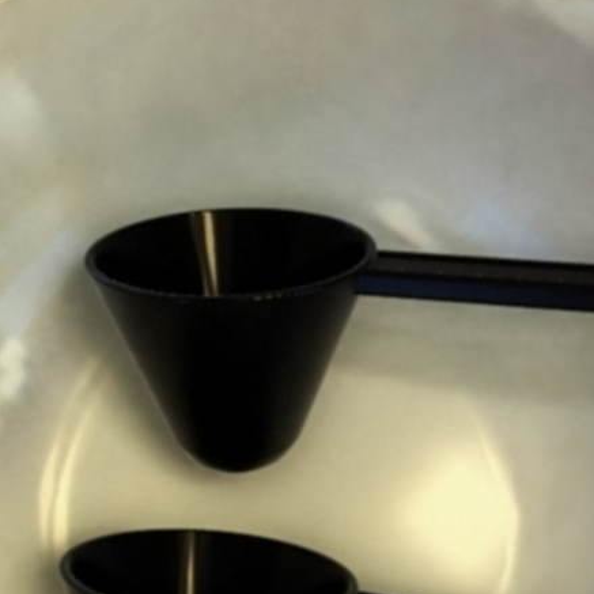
Q1. Please give distance of point [159, 287] from point [158, 63]. Report lengths in centimeters. No need to be exact.
A1. roughly 3 centimeters

Q2. Please give distance of point [176, 311] from point [23, 379]. Report lengths in centimeters. No need to be exact.
A2. roughly 4 centimeters

Q3. Please give distance of point [59, 117] from point [283, 246]. Report lengths in centimeters. No need to be exact.
A3. roughly 3 centimeters

